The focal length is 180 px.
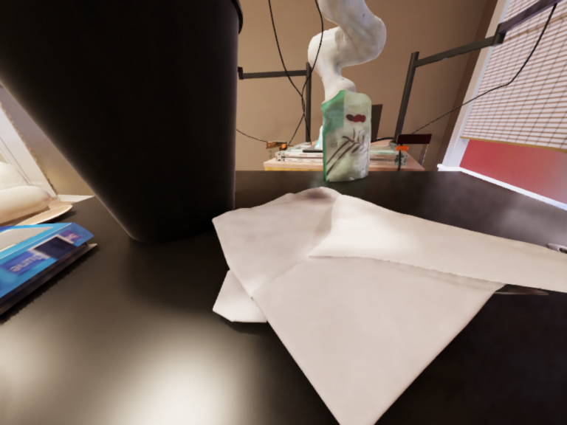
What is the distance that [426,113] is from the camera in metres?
1.420

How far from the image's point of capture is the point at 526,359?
0.118 metres

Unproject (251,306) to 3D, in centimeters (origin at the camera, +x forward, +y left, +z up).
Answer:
(14.5, 2.6, -7.5)

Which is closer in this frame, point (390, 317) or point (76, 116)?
point (390, 317)

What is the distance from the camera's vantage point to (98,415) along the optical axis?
0.103 meters

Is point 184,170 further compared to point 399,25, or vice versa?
point 399,25

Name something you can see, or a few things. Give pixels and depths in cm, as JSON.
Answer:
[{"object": "paper napkin", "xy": [425, 246], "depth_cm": 13.4}, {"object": "green white pouch", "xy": [354, 140], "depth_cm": 44.8}]

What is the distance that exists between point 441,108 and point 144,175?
1966 mm

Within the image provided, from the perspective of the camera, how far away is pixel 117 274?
0.671ft

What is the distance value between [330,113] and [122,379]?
0.506 metres

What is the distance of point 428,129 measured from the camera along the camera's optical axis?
1.463 m

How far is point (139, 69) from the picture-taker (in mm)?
155

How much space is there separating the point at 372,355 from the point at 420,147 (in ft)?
6.309

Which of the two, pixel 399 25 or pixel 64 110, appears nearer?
pixel 64 110

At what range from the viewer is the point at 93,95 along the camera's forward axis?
153 millimetres

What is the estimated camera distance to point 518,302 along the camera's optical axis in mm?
153

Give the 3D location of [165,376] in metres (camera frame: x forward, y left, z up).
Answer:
(0.118, 0.077, -0.107)

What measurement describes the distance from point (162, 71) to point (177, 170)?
9.2cm
